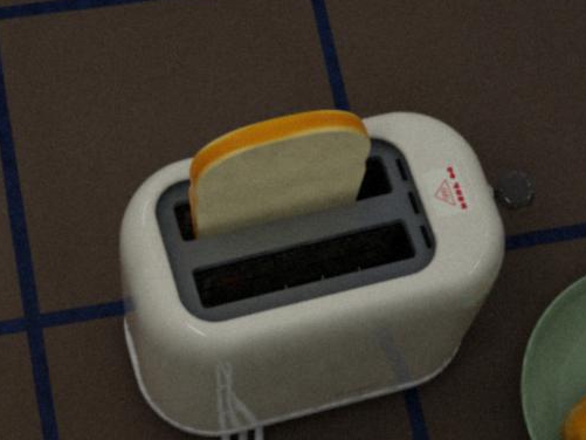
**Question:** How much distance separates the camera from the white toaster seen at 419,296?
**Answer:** 89.0 centimetres

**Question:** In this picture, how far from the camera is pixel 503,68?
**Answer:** 114.6 centimetres

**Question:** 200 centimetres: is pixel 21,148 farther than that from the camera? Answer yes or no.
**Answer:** no

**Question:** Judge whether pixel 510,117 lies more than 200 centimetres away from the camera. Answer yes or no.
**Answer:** no

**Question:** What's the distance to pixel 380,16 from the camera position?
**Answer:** 115.3 centimetres

